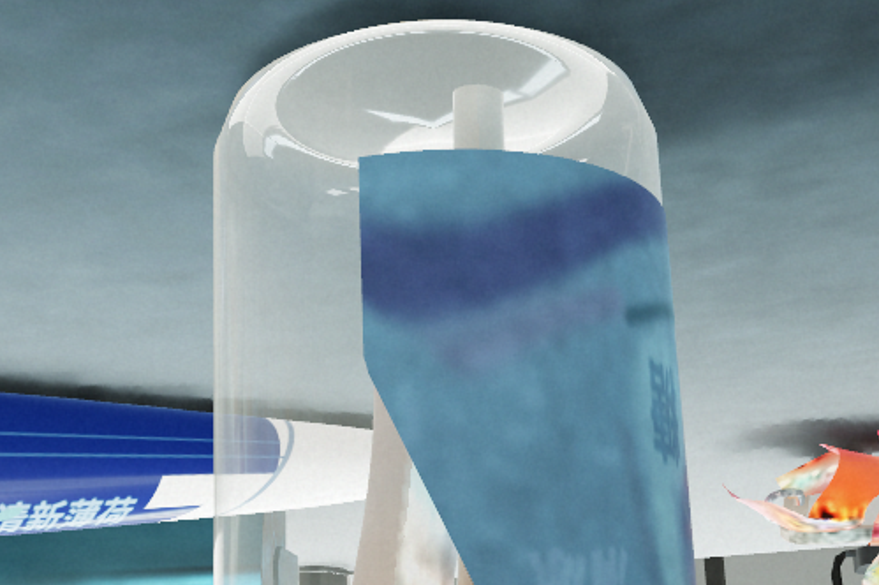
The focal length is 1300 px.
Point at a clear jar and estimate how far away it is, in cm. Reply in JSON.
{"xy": [400, 513], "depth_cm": 13.1}
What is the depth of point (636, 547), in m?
0.136
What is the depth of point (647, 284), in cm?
14.7
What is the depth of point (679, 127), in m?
0.181
